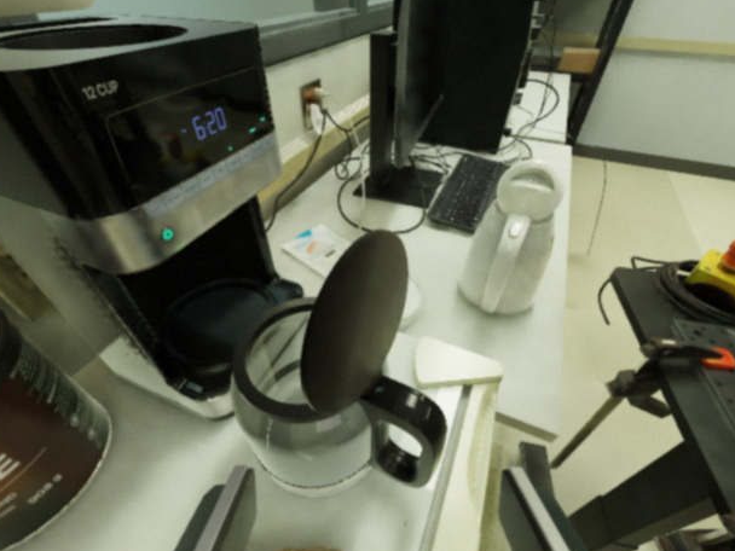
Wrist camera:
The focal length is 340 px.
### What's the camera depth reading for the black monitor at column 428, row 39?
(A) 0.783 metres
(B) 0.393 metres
A

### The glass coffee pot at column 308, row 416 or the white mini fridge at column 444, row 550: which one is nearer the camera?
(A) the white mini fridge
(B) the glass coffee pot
B

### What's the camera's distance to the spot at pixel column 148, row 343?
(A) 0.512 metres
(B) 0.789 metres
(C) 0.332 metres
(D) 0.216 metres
C

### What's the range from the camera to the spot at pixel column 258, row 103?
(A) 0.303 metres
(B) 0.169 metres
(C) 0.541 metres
A

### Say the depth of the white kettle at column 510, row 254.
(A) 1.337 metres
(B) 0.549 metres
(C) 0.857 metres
B

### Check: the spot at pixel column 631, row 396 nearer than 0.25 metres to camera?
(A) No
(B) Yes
A

